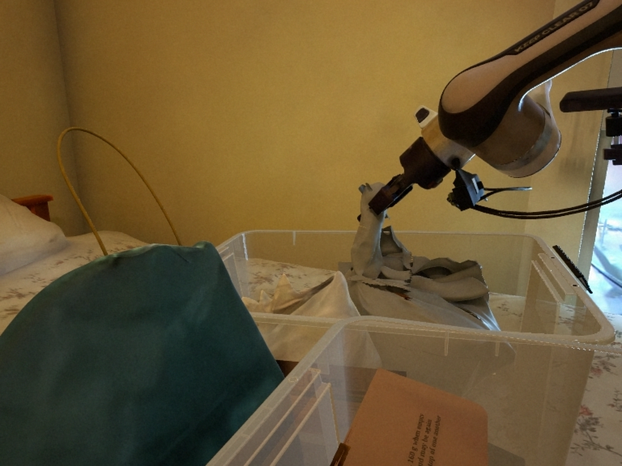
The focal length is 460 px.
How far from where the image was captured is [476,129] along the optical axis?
0.544m

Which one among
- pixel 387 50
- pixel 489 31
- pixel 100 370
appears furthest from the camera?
pixel 387 50

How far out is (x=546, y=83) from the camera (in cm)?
62.1

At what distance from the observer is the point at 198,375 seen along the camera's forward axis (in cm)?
35.4

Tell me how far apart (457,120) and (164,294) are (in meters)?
0.401

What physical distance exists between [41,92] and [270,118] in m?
1.062

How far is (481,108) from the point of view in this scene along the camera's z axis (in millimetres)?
533

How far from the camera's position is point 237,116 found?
1585mm

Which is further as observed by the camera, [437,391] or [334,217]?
[334,217]

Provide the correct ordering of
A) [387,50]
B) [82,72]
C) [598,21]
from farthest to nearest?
[82,72], [387,50], [598,21]

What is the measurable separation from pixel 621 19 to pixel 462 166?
11.28 inches

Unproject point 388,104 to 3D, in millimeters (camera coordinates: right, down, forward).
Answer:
(224, -371, 1324)

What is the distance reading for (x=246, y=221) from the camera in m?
1.669

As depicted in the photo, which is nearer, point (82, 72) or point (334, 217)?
point (334, 217)

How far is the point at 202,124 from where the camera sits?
1.666 m

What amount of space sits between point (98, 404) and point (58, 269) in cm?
116.1

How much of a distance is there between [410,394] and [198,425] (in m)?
0.172

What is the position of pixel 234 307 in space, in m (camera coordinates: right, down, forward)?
(-0.070, 0.068, 0.418)

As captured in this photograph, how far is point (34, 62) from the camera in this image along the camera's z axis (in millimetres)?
1850

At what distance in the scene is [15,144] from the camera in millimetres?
1815

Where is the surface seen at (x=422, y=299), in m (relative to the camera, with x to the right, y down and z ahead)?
(0.180, 0.108, 0.741)

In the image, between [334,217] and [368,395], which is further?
[334,217]

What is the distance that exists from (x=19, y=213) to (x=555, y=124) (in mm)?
1441
